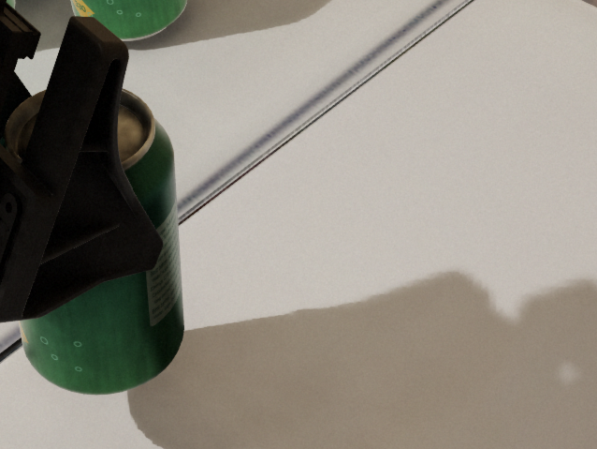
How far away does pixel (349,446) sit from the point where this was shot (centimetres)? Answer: Approximately 54.9 cm.
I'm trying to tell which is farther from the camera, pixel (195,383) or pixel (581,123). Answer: Pixel (581,123).
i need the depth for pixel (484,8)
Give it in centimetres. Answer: Approximately 73.2 cm.
